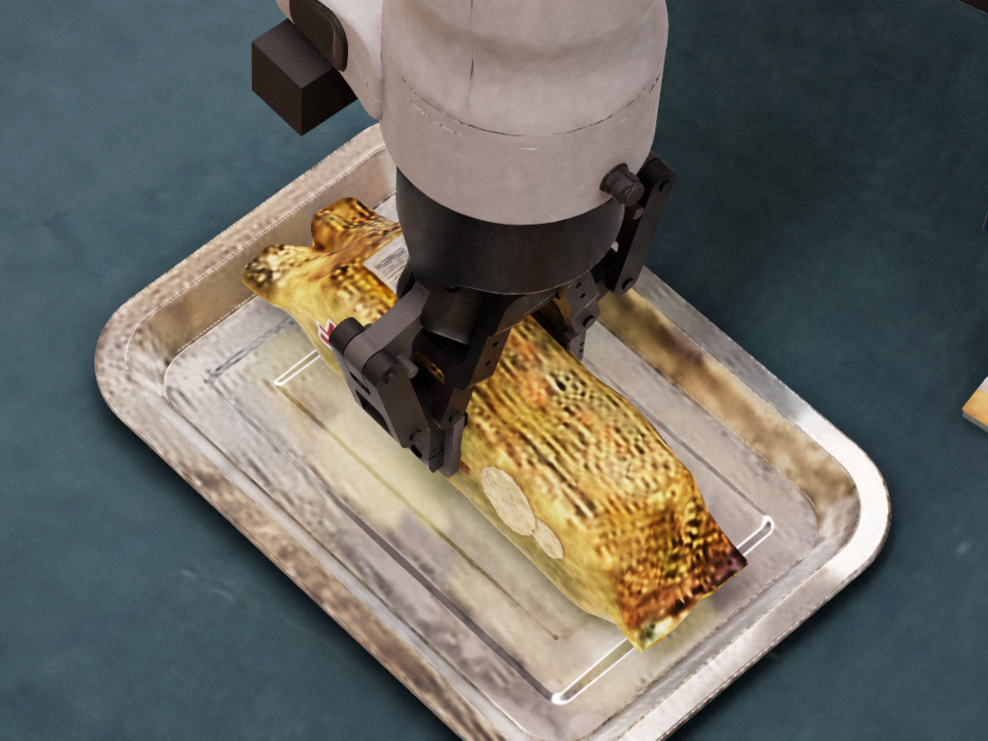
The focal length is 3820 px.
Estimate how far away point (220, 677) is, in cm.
131.4
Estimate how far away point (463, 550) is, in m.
1.346
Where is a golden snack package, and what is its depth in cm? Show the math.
Pixel: (588, 467)
Edge pixels: (524, 553), (651, 423)
Span in the image = sqrt((651 - 524)^2 + (553 - 423)^2) = 182 px
Actual span: about 6.4 cm
Distance from the camera = focal length * actual span / span in the image = 3820 * 6.4 / 182 = 134.3 cm
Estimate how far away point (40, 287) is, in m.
1.407
